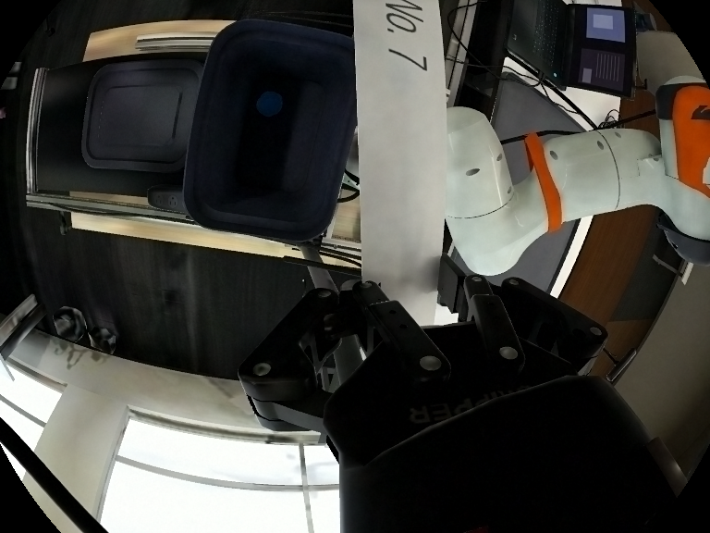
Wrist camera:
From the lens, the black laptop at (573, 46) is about 49.3 centimetres away.
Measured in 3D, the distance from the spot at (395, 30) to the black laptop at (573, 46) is 105.1 centimetres.
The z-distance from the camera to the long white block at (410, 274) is 14.1 centimetres.
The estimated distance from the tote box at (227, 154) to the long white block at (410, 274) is 55.9 centimetres.
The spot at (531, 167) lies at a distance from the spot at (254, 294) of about 155.7 centimetres.
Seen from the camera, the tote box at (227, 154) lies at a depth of 52.9 centimetres.
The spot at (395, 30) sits 8.7 centimetres from the camera.
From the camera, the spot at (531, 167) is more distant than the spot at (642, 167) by 15.9 centimetres.
